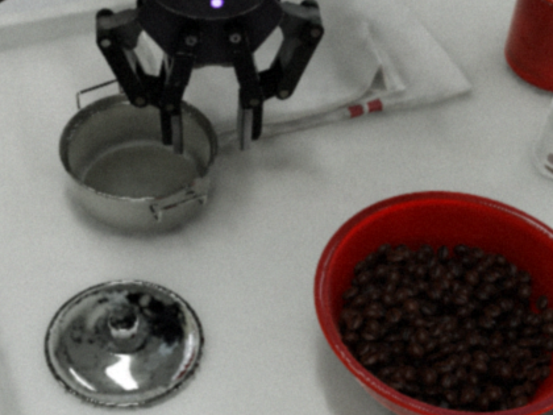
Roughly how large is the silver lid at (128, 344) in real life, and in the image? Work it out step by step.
Actual span: about 9.3 cm
Endpoints: (43, 344), (203, 344)
Span in pixels = 203 - 43 = 160 px
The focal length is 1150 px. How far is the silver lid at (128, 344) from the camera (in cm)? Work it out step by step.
Depth = focal length * actual span / span in pixels = 1150 * 9.3 / 160 = 66.8 cm
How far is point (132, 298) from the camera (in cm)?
68.5
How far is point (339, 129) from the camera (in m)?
0.804
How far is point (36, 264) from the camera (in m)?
0.713
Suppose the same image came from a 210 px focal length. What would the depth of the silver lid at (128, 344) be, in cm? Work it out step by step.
Depth = focal length * actual span / span in pixels = 210 * 9.3 / 160 = 12.2 cm
